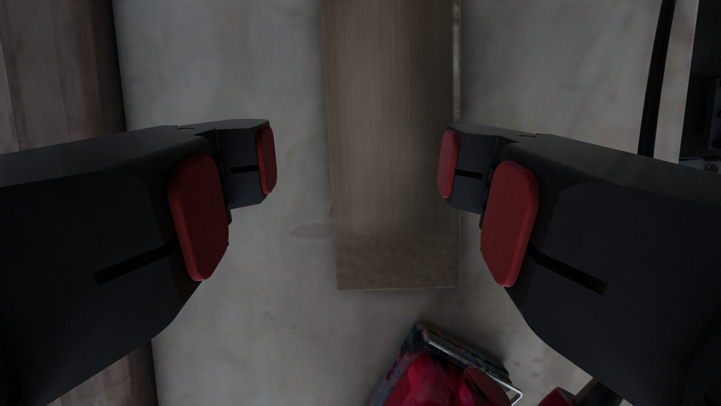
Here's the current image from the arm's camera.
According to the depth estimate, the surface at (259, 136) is 13.0 centimetres from the camera.
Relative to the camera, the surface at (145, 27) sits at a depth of 21.1 centimetres.
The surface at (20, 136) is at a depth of 17.5 centimetres.
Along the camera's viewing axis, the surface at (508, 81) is 21.1 centimetres out.
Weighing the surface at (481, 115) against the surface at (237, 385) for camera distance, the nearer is the surface at (481, 115).
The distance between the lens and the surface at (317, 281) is 23.5 centimetres.
